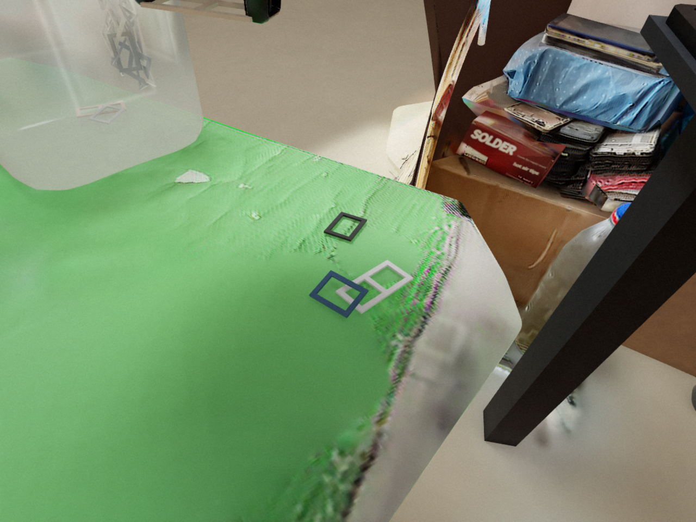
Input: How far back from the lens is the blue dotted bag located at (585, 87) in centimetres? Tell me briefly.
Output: Depth: 59.4 cm.
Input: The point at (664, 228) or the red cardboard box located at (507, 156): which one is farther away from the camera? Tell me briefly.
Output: The red cardboard box located at (507, 156) is further away.
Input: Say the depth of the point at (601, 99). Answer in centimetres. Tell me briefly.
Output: About 58.7 cm.
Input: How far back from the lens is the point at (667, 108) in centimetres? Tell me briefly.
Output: Roughly 60.1 cm.
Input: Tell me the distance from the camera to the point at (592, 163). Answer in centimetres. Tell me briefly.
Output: Somewhere near 58.9 cm.
